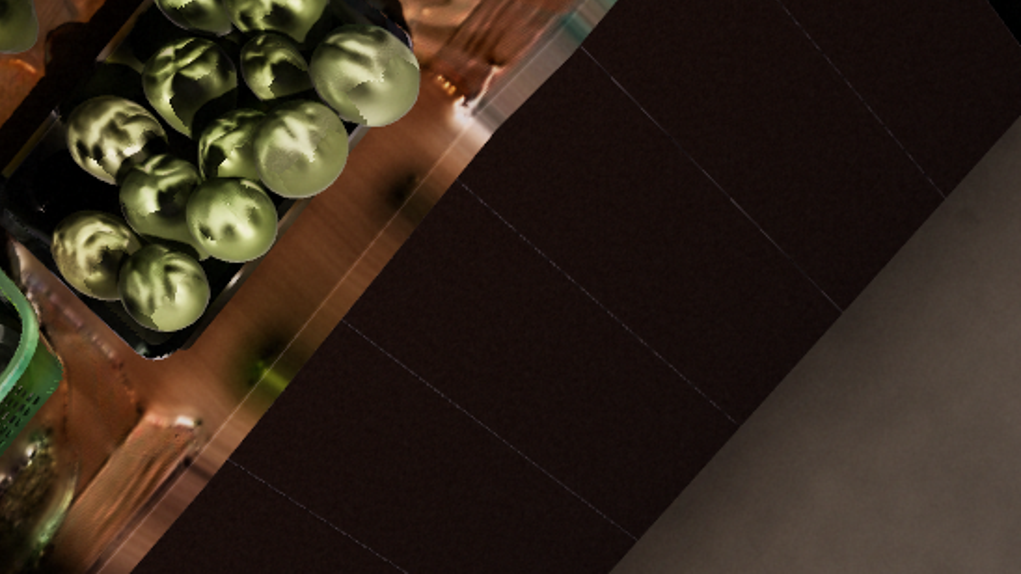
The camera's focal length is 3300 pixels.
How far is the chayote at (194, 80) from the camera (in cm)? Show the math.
True span ≈ 7.3 cm
Edge pixels: (158, 113), (225, 53)
Span in pixels = √((225 - 158)² + (113 - 53)²) = 90 px
Depth = focal length × true span / span in pixels = 3300 × 7.3 / 90 = 267.7 cm
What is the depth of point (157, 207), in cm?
259.6
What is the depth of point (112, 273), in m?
2.605
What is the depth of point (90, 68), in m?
2.769
